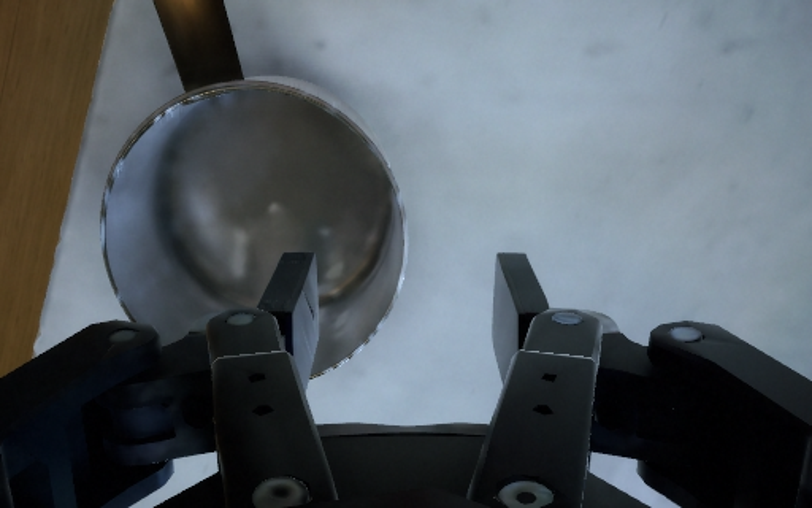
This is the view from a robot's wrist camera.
Prompt: Compute the distance from the fingertips to point (433, 188). Measure in cm.
Response: About 8.7 cm.

Prompt: To point my fingers straight at point (130, 53), up or down in my image?
Response: Shift up, then it points at point (130, 53).

Prompt: my fingertips and point (359, 250), less than 6.3 cm apart? Write 1 for yes and 0 for no.
Response: 0

Prompt: How far must the end effector move forward until its tips are level with point (130, 53) (cm)?
Response: 8.7 cm from the fingertips.

Prompt: What lateral correction lines the TCP up with point (130, 53) (cm)?
Response: About 8.4 cm to the left, I think.

